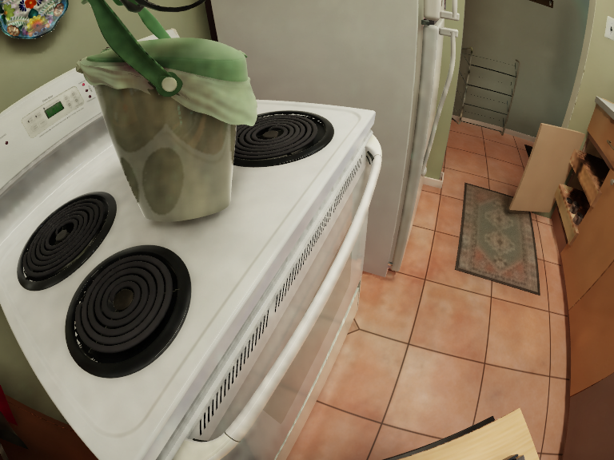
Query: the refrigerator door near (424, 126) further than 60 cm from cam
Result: yes
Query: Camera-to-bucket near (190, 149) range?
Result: 30.7 cm
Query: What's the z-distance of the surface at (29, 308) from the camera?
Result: 29.8 cm
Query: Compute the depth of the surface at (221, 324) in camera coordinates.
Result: 27.9 cm
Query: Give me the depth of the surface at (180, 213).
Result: 37.5 cm
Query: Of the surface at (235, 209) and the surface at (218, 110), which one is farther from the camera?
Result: the surface at (235, 209)
